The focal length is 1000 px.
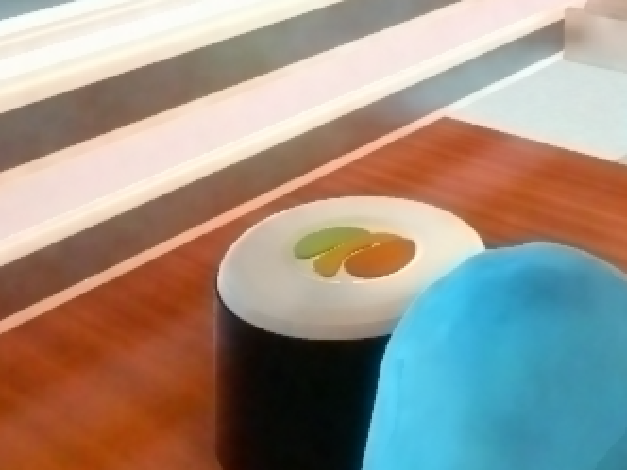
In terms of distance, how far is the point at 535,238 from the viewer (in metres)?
0.184

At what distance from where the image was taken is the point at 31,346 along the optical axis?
0.165m

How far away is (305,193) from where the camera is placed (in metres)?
0.209

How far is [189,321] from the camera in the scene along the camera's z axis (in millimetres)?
168

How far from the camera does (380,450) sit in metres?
0.070

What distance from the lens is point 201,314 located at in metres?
0.170

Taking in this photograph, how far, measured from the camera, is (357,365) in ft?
0.371

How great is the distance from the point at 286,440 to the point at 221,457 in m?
0.015

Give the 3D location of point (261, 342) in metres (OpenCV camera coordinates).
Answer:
(-0.006, 0.012, 0.116)

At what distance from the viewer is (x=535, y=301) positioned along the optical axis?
0.218 feet

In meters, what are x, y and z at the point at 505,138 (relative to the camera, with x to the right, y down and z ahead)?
(0.044, -0.022, 0.227)

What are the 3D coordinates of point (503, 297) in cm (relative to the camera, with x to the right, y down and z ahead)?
(1.3, 0.4, 6.7)

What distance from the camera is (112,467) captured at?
13.6 cm
